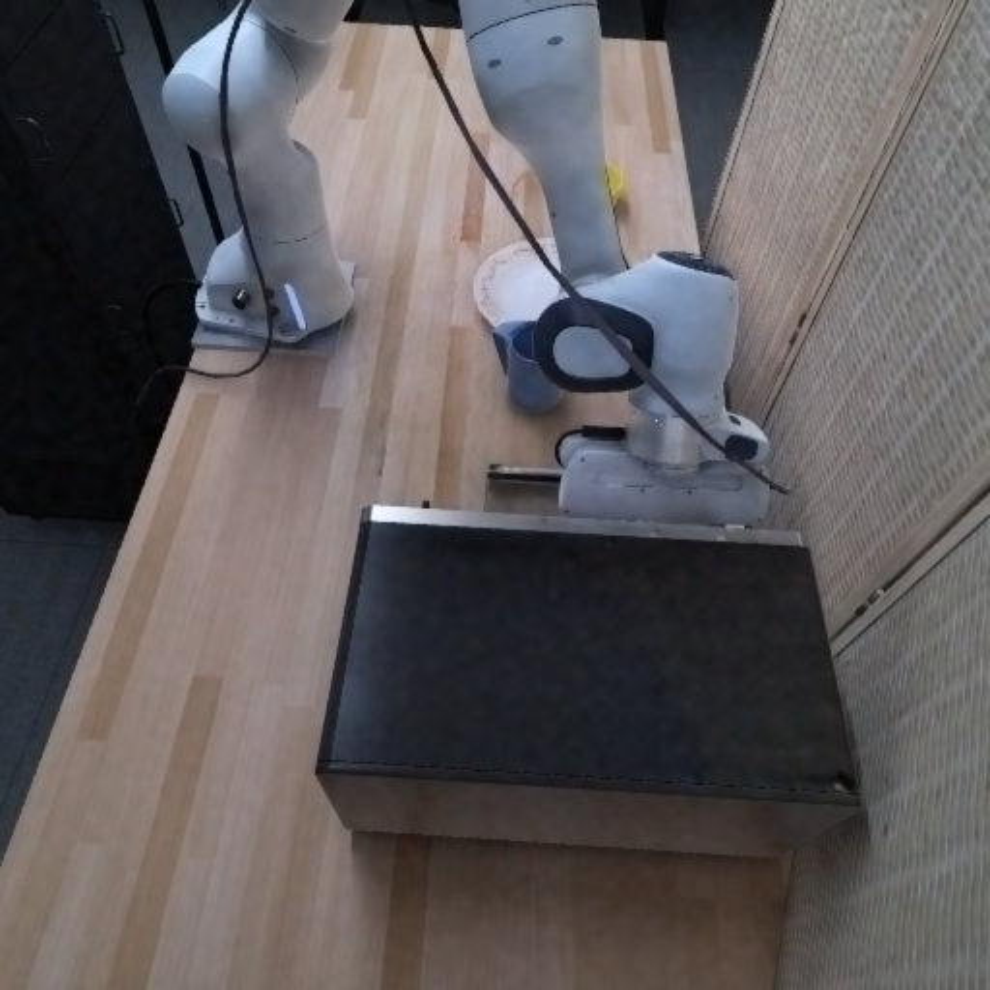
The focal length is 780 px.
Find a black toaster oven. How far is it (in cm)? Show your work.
Pixel: (700, 666)
Edge pixels: (338, 641), (834, 674)
Apparent span = sqrt((834 - 338)^2 + (674 - 641)^2) = 497 px
True span ≈ 40.8 cm
Depth = focal length * true span / apparent span = 780 * 40.8 / 497 = 64.0 cm
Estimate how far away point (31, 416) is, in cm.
149.7
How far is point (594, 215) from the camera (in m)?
0.752
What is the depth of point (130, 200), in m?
1.369
